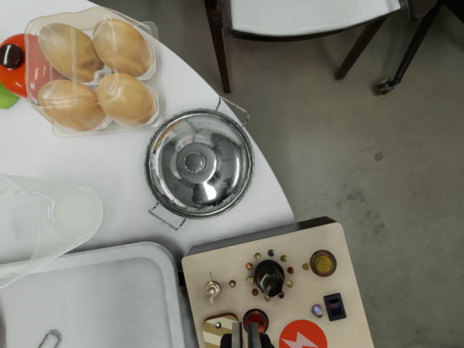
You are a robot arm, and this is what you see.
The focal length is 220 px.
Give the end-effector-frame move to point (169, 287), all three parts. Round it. Left 7 centimeters / up 1 centimeter / forward 5 centimeters
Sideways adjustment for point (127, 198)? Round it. Left 12 centimeters
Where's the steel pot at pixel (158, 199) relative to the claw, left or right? Left
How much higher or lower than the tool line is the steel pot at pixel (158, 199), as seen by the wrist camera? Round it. Up 9 centimeters
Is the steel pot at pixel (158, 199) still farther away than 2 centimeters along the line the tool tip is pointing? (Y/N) Y
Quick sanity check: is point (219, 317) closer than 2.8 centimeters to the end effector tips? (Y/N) N
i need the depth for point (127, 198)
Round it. 24 centimeters
